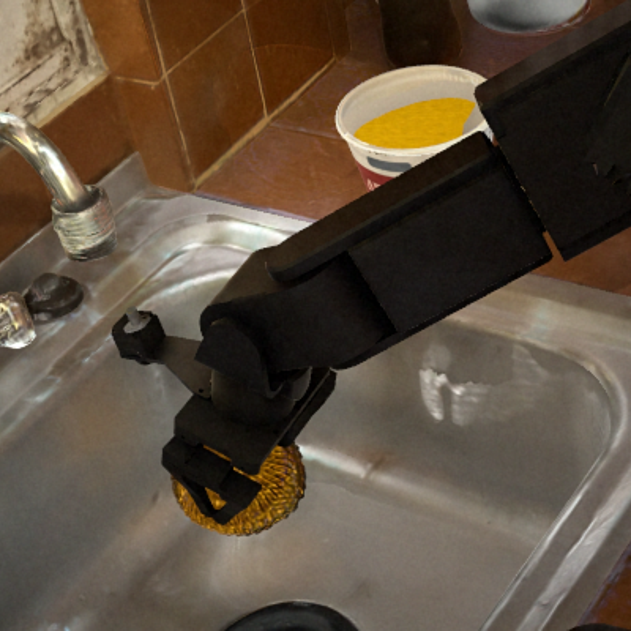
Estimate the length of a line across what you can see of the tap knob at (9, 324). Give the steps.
Actual size ≈ 3.7 cm
Edges: (0, 295), (17, 348)
Size in the image = √((17 - 0)² + (348 - 295)²) = 56 px
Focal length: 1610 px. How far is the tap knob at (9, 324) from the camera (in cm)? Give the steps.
Depth = focal length · actual size / size in the image = 1610 · 3.7 / 56 = 106.4 cm
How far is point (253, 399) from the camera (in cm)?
102.4
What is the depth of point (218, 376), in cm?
102.9
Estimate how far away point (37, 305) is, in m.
1.14
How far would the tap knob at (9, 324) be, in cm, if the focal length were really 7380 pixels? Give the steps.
Depth = focal length · actual size / size in the image = 7380 · 3.7 / 56 = 487.6 cm
